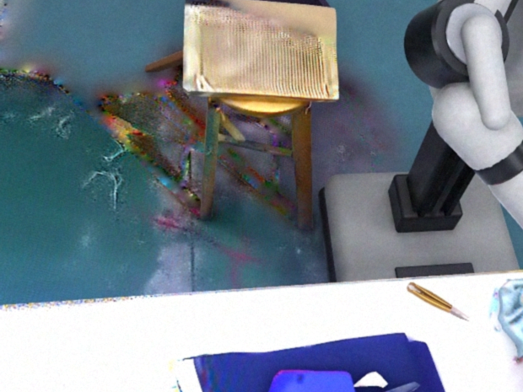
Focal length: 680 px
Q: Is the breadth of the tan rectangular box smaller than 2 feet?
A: Yes
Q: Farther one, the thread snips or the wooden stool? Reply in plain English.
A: The more distant is the wooden stool.
